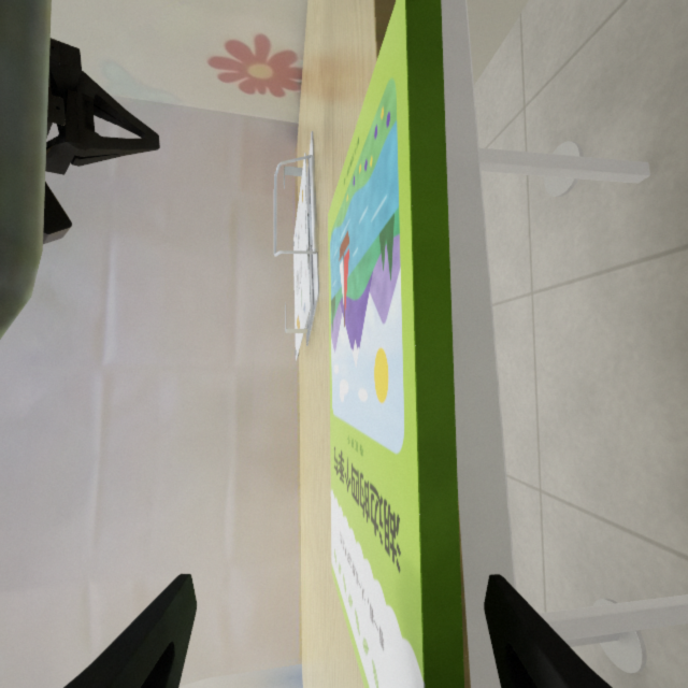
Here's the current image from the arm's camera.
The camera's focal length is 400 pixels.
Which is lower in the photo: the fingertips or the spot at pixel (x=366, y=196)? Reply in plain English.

The fingertips are lower in the photo.

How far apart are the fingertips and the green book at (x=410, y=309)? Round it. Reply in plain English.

Around 8 centimeters, I'd say.

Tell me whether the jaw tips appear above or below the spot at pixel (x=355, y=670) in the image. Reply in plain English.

The jaw tips appear above the spot at pixel (x=355, y=670) in the image.

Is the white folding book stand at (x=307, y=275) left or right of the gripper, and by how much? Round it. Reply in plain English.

4 centimeters left, approximately.

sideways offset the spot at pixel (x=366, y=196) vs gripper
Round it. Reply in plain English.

Roughly 1 centimeter right for the spot at pixel (x=366, y=196).

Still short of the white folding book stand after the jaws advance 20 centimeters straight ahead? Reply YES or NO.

YES

